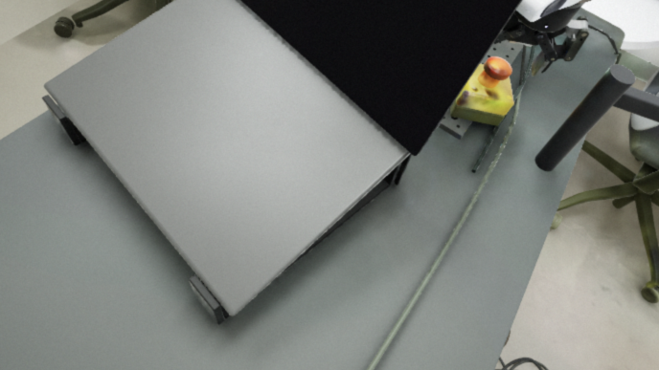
ok so point x=646, y=148 and point x=381, y=15, which one is further away from the camera in this shot
=> That would be point x=646, y=148.
Can you measure the laptop at x=414, y=3 to point x=355, y=19? Report lengths in inches. Round it.
=> The distance is about 3 in.
the depth at the laptop at x=414, y=3? Report lengths in inches. Round it.
=> The laptop at x=414, y=3 sits about 15 in away.
From where this photo was taken, how far away is point x=355, y=19? Report lengths in inches. Round it.
=> Looks like 18 in.
Range to point x=359, y=56? Report lengths in inches. Round it.
=> The depth is 18 in.
